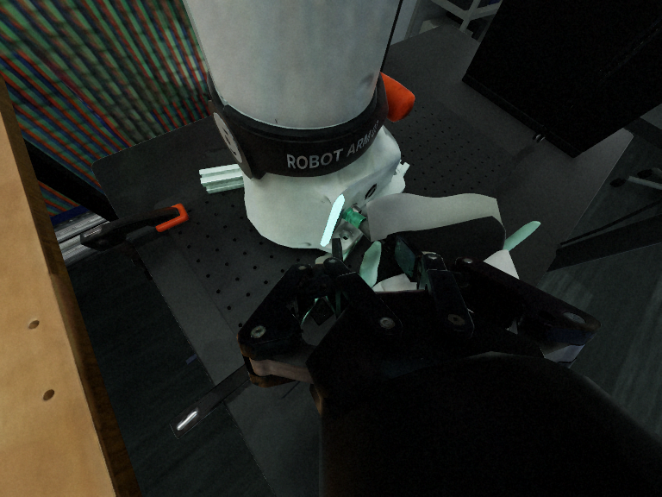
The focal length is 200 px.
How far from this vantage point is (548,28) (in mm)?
383

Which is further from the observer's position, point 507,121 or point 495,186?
point 507,121

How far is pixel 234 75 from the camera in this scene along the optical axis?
3.96 inches

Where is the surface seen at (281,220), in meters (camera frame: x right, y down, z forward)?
(-0.050, -0.029, 0.204)

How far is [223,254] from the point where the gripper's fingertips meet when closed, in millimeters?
198

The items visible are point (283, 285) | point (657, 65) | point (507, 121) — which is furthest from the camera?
point (507, 121)

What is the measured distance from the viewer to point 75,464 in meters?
0.184

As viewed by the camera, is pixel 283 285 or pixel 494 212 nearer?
pixel 283 285

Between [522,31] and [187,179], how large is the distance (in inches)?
28.07

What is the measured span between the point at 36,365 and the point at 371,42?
41.0 centimetres

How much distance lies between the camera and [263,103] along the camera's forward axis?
0.352ft

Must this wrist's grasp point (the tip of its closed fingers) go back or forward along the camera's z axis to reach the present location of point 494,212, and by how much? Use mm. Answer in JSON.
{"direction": "forward", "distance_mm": 62}

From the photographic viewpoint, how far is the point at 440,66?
22.47 inches

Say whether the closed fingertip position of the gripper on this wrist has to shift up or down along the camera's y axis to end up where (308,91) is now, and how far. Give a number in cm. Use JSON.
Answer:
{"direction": "up", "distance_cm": 7.8}

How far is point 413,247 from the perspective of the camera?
144 mm

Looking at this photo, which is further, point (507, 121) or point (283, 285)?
point (507, 121)

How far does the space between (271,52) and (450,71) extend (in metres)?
0.734

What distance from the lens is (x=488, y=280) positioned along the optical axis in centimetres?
10.5

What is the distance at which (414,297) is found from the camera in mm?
95

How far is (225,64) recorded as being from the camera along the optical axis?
0.098m

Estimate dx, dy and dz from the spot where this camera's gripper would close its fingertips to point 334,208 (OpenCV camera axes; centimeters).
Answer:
(-2.8, -3.3, 0.3)

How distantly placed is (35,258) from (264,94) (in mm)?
375

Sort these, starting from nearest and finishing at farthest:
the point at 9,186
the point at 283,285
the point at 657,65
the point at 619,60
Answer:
the point at 283,285
the point at 9,186
the point at 657,65
the point at 619,60

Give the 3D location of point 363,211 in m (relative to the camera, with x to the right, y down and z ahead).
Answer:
(0.042, -0.047, 0.259)

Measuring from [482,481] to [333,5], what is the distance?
13.5cm

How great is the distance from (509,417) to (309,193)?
0.160m

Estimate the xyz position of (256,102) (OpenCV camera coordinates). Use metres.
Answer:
(-0.040, -0.079, 0.108)
